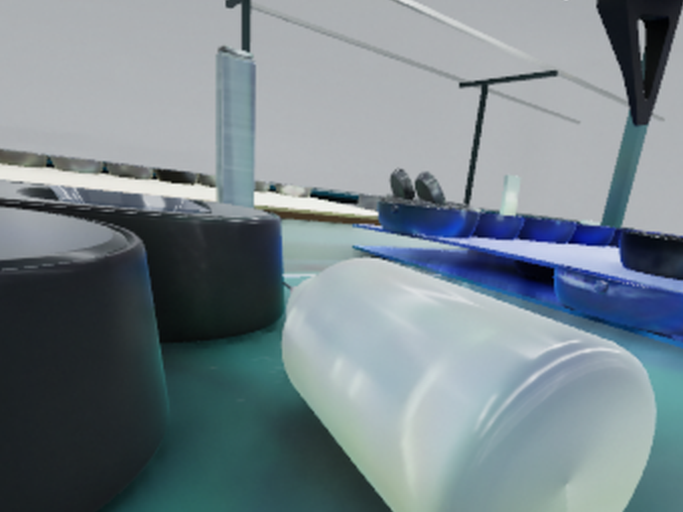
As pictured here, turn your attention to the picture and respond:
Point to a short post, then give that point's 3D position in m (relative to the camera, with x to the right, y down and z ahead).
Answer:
(238, 103), at (-0.049, -0.072, 0.283)

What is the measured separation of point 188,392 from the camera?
0.122 metres

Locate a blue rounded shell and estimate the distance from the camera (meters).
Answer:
(673,317), 0.203 meters

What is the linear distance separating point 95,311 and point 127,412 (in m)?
0.019

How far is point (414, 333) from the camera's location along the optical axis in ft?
0.219

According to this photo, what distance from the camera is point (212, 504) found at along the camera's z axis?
0.077 metres

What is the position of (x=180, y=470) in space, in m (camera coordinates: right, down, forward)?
(-0.030, 0.043, 0.087)

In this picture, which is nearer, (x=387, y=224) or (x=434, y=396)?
(x=434, y=396)

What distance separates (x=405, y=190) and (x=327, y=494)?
1.000 metres

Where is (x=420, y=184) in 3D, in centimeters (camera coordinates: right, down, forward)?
(18.1, -12.3, 99.8)

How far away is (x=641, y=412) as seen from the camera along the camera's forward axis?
0.056 m

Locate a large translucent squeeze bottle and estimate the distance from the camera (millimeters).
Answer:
(561, 406), 48 millimeters

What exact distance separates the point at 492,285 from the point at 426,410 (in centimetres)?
27.4

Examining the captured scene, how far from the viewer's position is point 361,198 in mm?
1148

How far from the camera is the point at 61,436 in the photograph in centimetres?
6.8

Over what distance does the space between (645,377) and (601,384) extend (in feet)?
0.035

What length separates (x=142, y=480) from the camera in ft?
0.274

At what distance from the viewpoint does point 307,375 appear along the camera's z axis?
89mm
